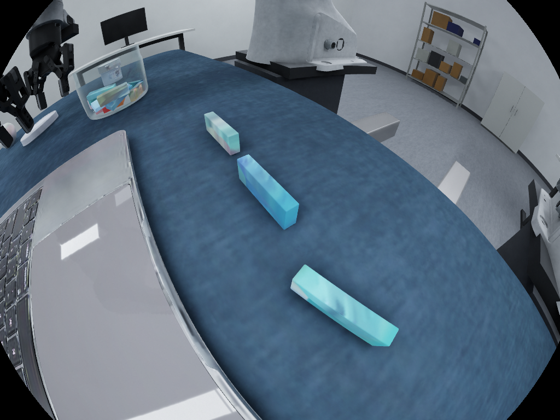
dist the mottled pale block at (211, 123) to the turquoise block at (373, 328)	147 mm.
distance from the clear jar at (116, 69) to the blue block at (260, 179)	230 mm.
depth reading for the turquoise block at (373, 328)	58 mm.
farthest of the clear jar at (116, 69) and the spot at (165, 357)	The clear jar at (116, 69).
the spot at (451, 182) vs the blue block at (260, 179) nearer	The blue block at (260, 179).
